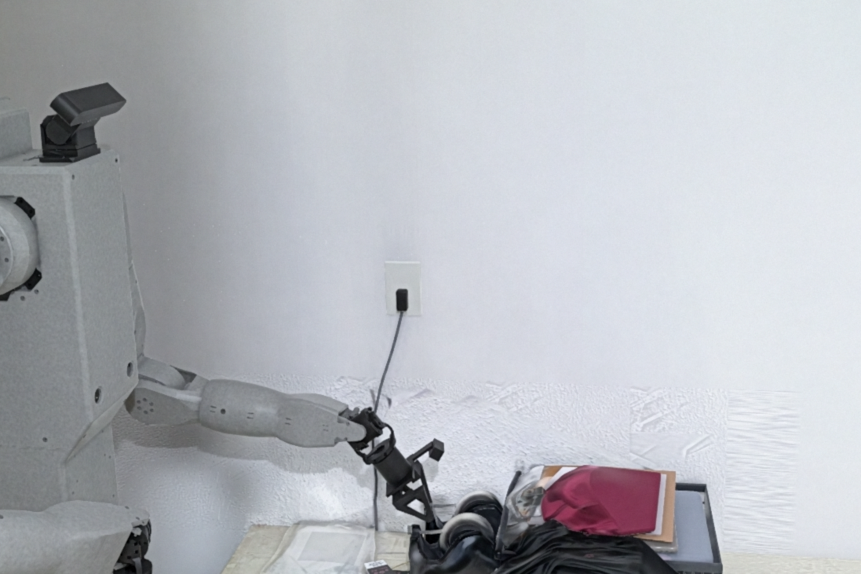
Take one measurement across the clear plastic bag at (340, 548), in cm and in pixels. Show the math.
True size ≈ 11.9 cm
Edge pixels: (305, 545), (360, 550)
Apparent size = √((360 − 305)² + (550 − 545)²) = 55 px
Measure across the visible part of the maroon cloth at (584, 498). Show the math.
True size ≈ 21.3 cm
Edge pixels: (544, 494), (657, 506)
Apparent size = √((657 − 544)² + (506 − 494)²) = 114 px
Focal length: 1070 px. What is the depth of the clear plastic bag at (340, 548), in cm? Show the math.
Distance from the camera = focal length × true size ÷ apparent size = 1070 × 11.9 ÷ 55 = 231.5 cm
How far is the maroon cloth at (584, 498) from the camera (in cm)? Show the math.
Distance from the camera = focal length × true size ÷ apparent size = 1070 × 21.3 ÷ 114 = 199.9 cm
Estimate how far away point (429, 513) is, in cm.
208.3
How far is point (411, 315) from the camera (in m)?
2.23
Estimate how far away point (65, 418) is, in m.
1.75
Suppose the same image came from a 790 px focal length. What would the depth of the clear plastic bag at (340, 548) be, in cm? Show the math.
Distance from the camera = focal length × true size ÷ apparent size = 790 × 11.9 ÷ 55 = 170.9 cm
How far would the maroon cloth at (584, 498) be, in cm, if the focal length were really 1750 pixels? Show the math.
Distance from the camera = focal length × true size ÷ apparent size = 1750 × 21.3 ÷ 114 = 327.0 cm
